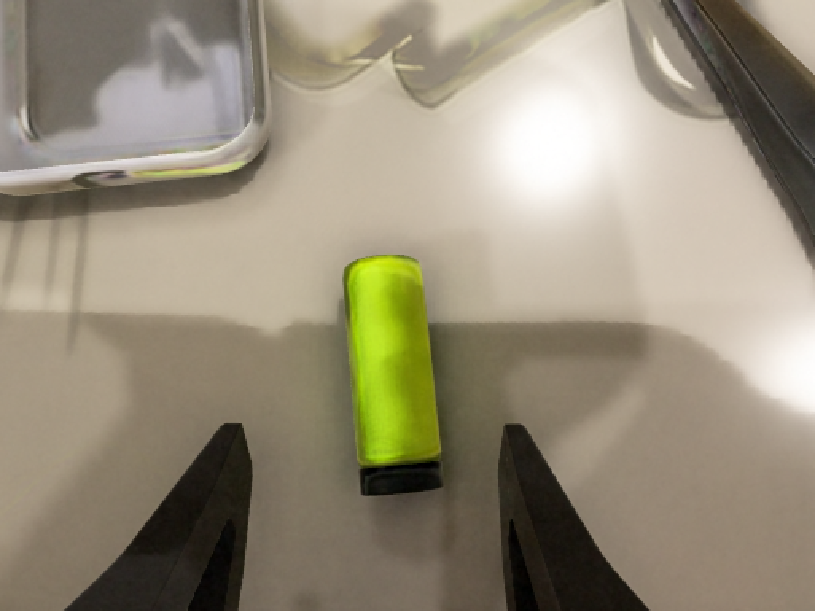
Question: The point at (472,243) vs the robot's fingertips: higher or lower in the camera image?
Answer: Higher

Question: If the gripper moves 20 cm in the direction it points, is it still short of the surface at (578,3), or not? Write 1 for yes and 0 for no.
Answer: 0

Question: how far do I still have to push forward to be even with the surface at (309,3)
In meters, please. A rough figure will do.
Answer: 0.11 m

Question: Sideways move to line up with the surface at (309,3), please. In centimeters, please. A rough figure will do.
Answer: Left 2 cm

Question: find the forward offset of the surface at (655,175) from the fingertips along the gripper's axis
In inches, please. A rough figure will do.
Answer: 3 in

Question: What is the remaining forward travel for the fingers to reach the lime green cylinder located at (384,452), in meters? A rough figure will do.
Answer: 0.01 m

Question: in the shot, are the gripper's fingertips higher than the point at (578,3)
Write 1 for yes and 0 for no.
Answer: 0

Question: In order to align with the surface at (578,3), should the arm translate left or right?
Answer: Right

